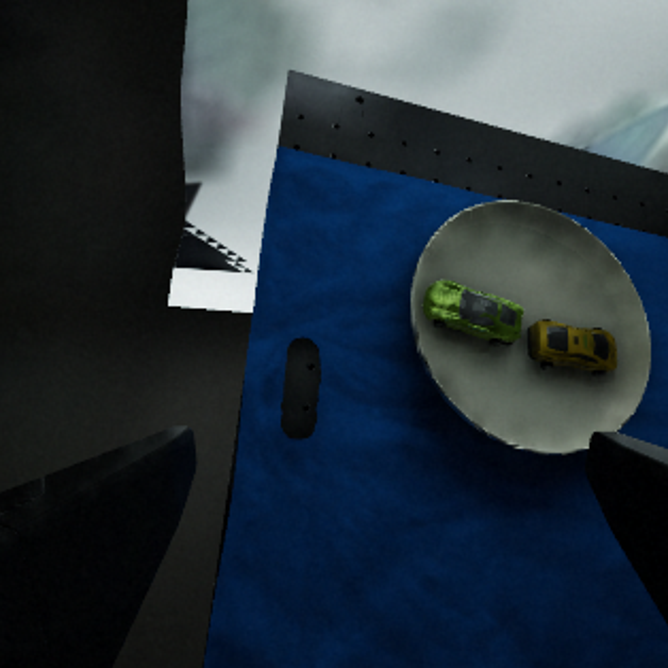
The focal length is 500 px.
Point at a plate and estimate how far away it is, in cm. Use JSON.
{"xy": [560, 284], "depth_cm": 41.1}
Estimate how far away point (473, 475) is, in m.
0.353
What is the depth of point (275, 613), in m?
0.300
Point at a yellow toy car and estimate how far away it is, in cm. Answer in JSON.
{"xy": [603, 354], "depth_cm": 38.1}
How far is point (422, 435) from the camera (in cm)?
35.2
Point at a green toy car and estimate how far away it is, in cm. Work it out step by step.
Position in the image: (479, 313)
Endpoints: (423, 297), (521, 329)
Span in the image = √((521 − 423)² + (329 − 297)²) = 103 px
Actual span ≈ 7.7 cm
Depth = focal length × actual span / span in the image = 500 × 7.7 / 103 = 37.4 cm
